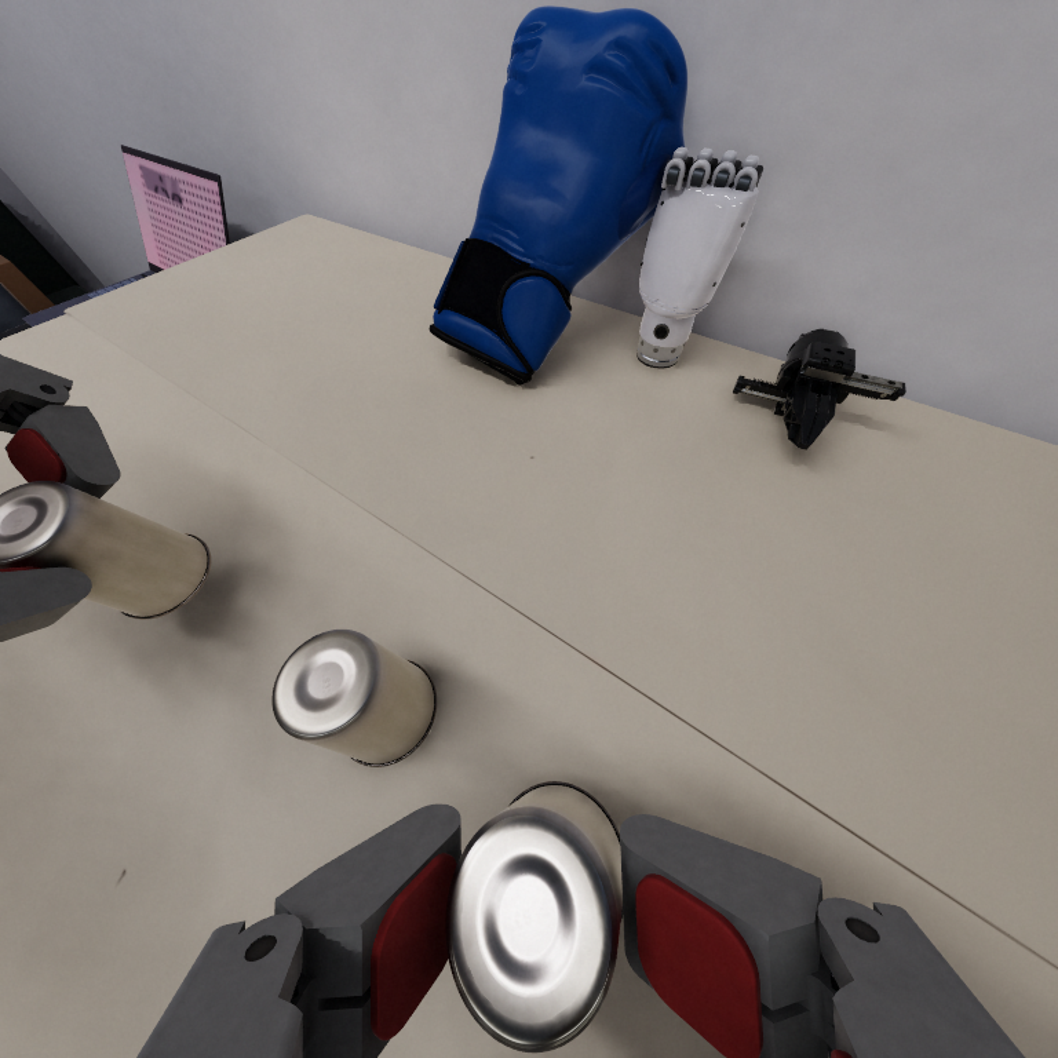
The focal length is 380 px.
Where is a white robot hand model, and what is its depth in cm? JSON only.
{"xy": [692, 227], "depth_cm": 32.5}
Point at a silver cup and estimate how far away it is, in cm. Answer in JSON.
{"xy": [514, 942], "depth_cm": 9.8}
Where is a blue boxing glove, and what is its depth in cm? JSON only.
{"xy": [590, 113], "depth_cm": 30.3}
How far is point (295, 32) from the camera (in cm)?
49.9
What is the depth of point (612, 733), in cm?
22.5
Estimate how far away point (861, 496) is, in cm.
31.8
